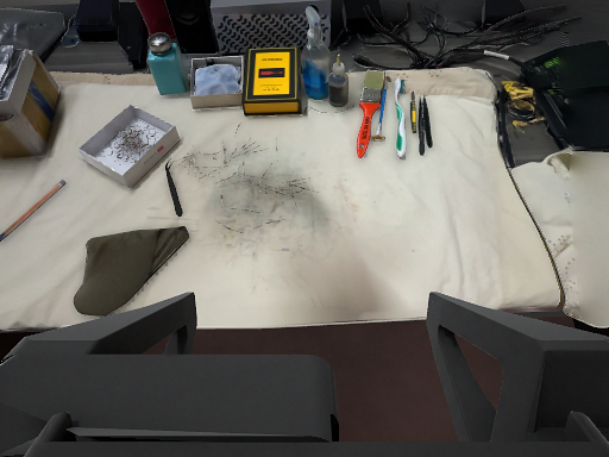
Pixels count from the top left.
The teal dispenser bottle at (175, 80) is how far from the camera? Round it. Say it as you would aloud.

Eighty-six centimetres

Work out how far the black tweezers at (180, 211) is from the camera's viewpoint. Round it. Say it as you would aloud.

Seventy-five centimetres

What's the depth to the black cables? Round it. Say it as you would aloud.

Ninety-one centimetres

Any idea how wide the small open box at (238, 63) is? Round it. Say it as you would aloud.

Ten centimetres

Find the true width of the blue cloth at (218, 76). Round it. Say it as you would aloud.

Eight centimetres

